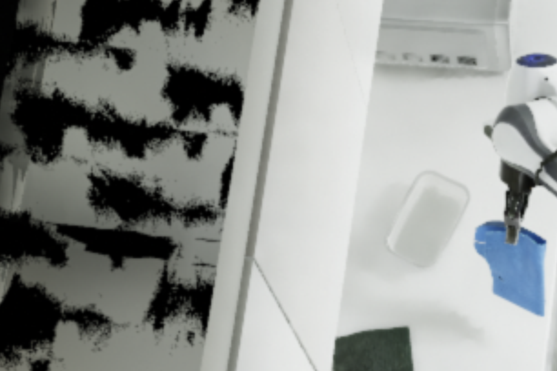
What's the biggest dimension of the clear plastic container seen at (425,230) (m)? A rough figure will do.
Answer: Somewhere around 0.2 m.
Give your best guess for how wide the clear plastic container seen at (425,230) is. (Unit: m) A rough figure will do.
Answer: Roughly 0.1 m.
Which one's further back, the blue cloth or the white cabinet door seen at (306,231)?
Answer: It would be the blue cloth.
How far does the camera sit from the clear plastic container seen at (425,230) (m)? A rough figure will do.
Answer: That's 3.8 m.
